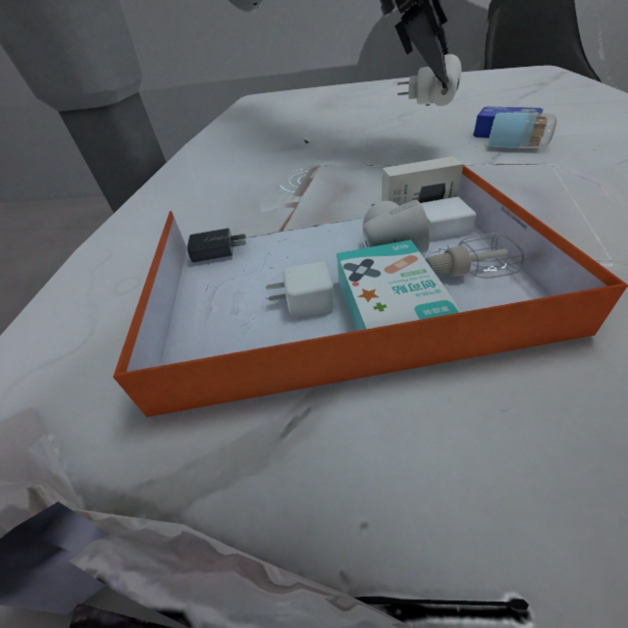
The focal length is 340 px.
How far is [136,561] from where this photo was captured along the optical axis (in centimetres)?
14.3

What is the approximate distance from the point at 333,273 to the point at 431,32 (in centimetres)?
30.1

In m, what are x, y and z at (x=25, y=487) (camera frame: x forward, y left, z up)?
(0.183, 0.153, -0.092)

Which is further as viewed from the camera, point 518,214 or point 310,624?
point 518,214

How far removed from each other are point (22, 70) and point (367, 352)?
24.93 inches

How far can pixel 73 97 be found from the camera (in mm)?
504

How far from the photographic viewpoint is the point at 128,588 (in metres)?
0.13

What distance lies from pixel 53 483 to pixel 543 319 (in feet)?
1.03

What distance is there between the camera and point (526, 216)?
28.6 centimetres

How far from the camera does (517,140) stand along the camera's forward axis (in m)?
0.48

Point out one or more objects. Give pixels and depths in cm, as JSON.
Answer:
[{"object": "clear refill bottle", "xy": [498, 260], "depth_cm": 27.9}, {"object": "white plug", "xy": [437, 95], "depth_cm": 44.4}, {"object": "light blue toothpick holder", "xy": [506, 130], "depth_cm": 48.3}, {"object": "white charger", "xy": [306, 285], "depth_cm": 27.6}]

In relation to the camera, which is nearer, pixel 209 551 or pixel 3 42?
pixel 209 551

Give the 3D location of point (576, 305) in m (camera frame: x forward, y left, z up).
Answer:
(0.219, -0.167, 0.005)

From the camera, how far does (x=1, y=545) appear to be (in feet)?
0.39

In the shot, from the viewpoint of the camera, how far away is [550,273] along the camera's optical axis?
0.890 feet

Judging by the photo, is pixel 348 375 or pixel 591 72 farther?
pixel 591 72

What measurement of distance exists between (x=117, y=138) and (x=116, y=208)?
136 mm

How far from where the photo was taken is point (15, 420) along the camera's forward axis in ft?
0.79
